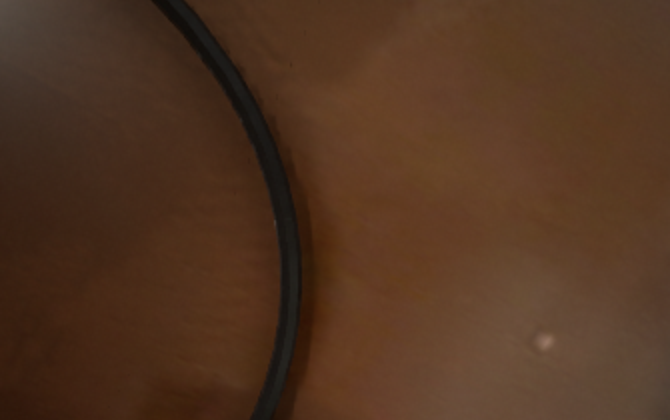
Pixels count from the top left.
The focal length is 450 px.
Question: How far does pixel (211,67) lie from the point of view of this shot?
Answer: 6.4 cm

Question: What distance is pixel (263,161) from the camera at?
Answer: 6.5 cm

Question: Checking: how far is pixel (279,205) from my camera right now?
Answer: 6.5 cm

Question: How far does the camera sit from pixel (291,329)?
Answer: 6.6 cm

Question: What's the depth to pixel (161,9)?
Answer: 6.4 cm

